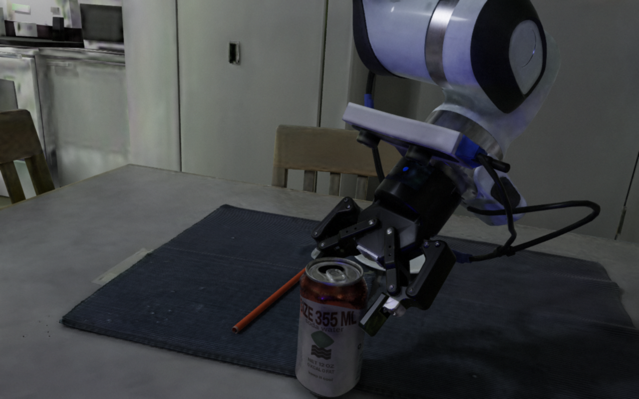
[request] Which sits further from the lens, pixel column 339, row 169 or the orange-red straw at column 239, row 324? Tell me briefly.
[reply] Pixel column 339, row 169 is the more distant one.
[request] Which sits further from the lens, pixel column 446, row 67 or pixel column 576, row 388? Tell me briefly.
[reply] Pixel column 576, row 388 is the more distant one.
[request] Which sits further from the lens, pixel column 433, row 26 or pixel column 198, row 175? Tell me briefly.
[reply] Pixel column 198, row 175 is the more distant one.
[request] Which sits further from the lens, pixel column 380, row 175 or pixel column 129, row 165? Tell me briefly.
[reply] Pixel column 129, row 165 is the more distant one.
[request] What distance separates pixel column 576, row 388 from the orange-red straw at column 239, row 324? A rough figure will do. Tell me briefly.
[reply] Just about 36 centimetres.
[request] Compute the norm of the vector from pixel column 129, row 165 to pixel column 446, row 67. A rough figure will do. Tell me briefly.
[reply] Close to 94 centimetres.
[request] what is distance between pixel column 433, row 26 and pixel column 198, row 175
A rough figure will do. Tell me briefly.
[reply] It's about 81 centimetres.
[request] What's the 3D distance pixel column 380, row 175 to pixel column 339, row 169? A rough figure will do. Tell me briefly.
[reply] 56 centimetres or so.
